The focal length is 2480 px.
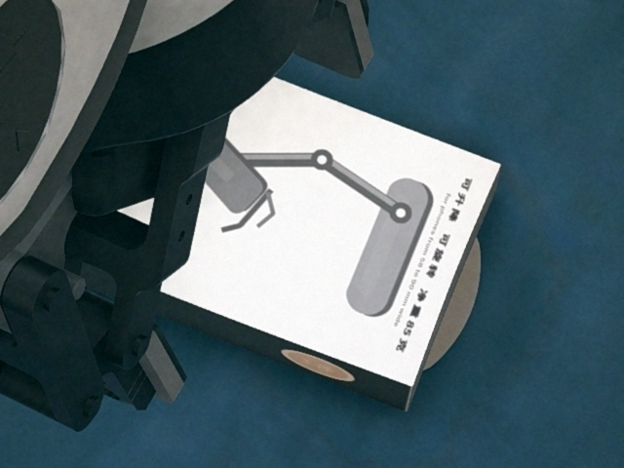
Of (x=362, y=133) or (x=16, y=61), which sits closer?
(x=16, y=61)

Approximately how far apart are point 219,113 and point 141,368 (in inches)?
4.09

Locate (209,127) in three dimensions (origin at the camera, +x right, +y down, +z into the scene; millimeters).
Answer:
(-21, -21, 498)

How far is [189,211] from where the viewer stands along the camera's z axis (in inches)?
20.23

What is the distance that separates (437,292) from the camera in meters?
0.652

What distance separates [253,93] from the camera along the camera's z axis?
469 mm

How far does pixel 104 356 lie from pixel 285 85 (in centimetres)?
15.6

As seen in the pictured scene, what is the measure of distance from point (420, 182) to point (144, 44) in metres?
0.245

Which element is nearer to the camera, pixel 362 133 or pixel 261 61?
pixel 261 61

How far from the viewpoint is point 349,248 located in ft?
2.149

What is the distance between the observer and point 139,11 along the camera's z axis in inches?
13.39

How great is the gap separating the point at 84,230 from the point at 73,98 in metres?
0.189

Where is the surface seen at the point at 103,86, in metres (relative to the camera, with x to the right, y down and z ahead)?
(-0.028, -0.020, 0.338)

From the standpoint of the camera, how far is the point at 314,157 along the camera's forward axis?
0.662 meters

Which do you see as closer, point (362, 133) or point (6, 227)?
point (6, 227)

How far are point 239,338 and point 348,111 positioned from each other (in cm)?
6.8

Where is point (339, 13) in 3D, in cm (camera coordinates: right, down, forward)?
(0.6, -5.1, 56.9)

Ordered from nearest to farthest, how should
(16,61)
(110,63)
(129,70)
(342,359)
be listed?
(16,61) → (110,63) → (129,70) → (342,359)

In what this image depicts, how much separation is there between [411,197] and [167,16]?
0.249 m

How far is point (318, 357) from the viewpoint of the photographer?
650 mm

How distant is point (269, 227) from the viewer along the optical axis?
0.656m

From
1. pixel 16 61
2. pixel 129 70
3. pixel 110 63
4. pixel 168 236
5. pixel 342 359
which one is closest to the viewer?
pixel 16 61

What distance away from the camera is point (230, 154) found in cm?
66.2
